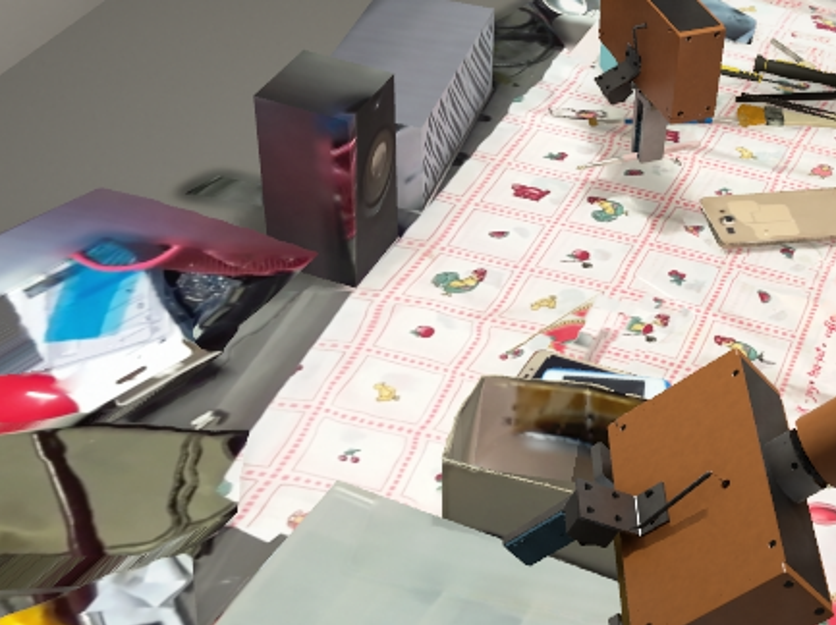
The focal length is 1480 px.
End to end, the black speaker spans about 191 millimetres.
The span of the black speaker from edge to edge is 117 millimetres.
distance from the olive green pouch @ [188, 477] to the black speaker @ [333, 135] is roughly 301 millimetres
